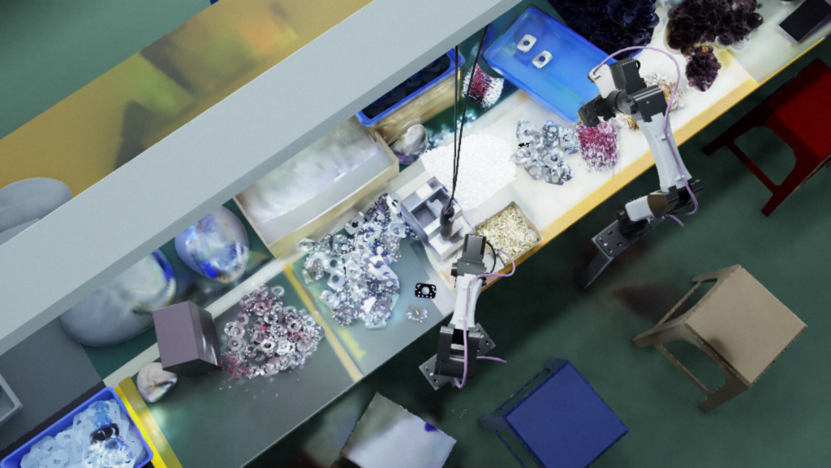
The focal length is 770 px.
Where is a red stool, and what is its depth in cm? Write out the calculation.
Pixel: (794, 121)
Opposite edges: (760, 102), (817, 171)
Size in pixels = √((817 − 760)² + (171 − 102)²) = 89 px
Physical size ≈ 32.4 cm
Depth = focal length × physical size ÷ size in pixels = 770 × 32.4 ÷ 89 = 280.3 cm
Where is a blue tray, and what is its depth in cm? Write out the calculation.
Pixel: (568, 92)
Opposite edges: (527, 93), (572, 30)
Size in pixels = √((572 − 527)² + (93 − 30)²) = 77 px
Physical size ≈ 24.1 cm
Depth = focal length × physical size ÷ size in pixels = 770 × 24.1 ÷ 77 = 241.0 cm
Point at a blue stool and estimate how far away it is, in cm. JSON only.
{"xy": [558, 438], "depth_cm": 238.0}
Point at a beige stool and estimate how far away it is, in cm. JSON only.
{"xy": [729, 322], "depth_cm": 245.7}
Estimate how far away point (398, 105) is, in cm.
210.4
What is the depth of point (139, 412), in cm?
215.9
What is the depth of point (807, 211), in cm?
301.4
